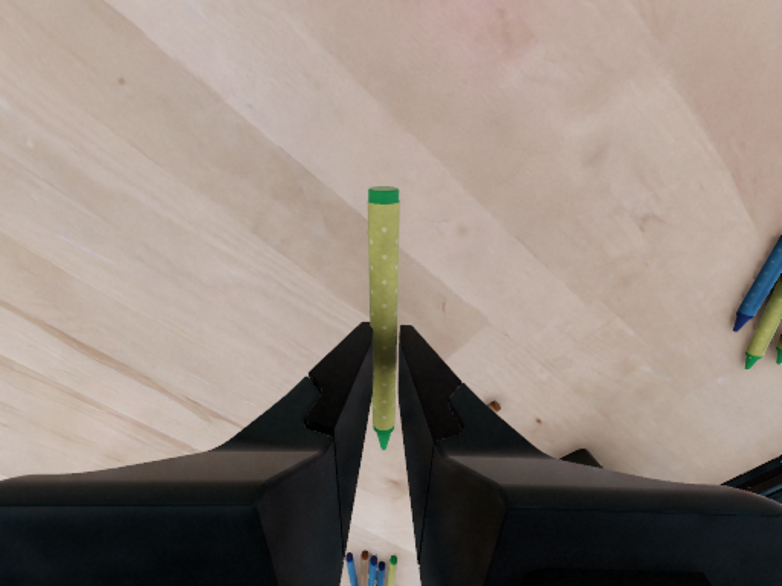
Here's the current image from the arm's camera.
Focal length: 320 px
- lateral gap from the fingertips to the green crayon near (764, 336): Right by 23.8 cm
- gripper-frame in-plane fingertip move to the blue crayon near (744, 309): Right by 21.8 cm, down by 3.9 cm
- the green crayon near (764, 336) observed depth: 20.4 cm
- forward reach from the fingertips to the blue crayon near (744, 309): 8.8 cm
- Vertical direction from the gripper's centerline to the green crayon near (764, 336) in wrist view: Down
